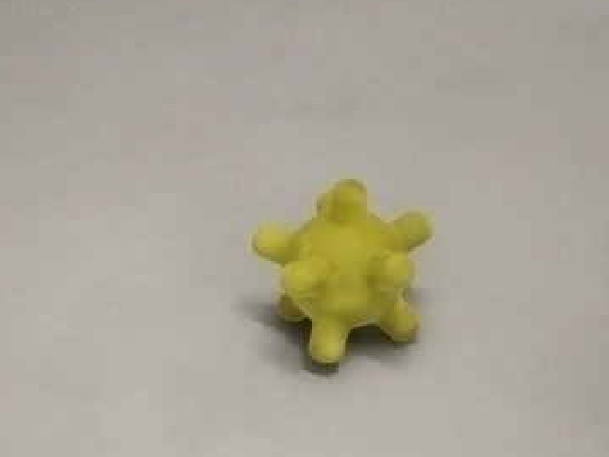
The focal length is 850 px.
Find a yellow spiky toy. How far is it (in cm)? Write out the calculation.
Pixel: (348, 292)
Edge pixels: (278, 301), (431, 235)
Size in pixels = √((431 − 278)² + (301 − 235)²) = 167 px
Real size ≈ 7.0 cm
Distance from the camera = focal length × real size / size in pixels = 850 × 7.0 / 167 = 35.6 cm
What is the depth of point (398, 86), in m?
0.526
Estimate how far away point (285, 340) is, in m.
0.371
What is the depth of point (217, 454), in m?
0.330
